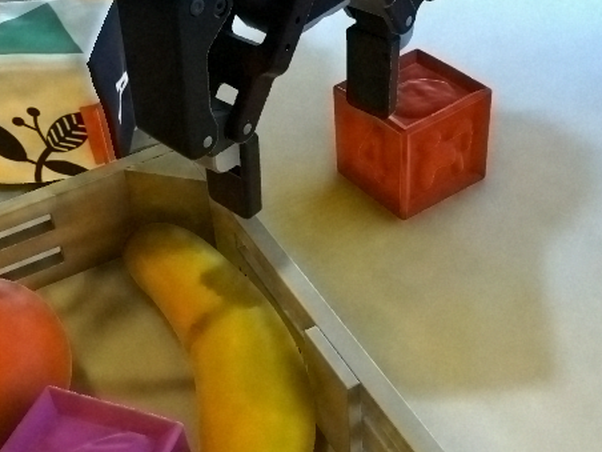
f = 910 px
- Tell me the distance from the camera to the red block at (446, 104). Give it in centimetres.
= 43.9
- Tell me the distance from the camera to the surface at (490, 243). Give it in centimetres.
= 43.9
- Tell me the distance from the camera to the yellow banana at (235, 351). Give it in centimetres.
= 33.4
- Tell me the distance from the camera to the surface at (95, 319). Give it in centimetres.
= 40.8
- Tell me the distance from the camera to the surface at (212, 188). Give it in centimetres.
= 34.2
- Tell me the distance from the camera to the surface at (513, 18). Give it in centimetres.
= 59.4
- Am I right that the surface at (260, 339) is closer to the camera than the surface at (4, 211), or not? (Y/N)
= Y
